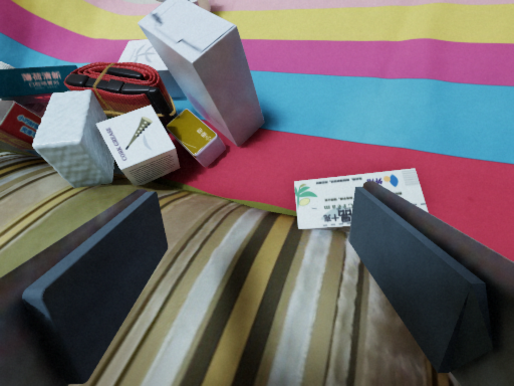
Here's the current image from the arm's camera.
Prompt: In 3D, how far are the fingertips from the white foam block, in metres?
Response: ~0.152 m

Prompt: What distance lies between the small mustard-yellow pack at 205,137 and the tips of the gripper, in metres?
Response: ~0.126 m

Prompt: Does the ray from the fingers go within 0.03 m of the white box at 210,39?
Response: nope

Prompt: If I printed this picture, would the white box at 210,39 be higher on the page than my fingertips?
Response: yep

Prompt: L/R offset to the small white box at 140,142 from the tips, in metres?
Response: left 0.082 m

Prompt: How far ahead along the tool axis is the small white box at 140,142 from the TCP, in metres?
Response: ~0.095 m

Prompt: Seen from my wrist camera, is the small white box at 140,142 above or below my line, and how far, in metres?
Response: up 0.010 m

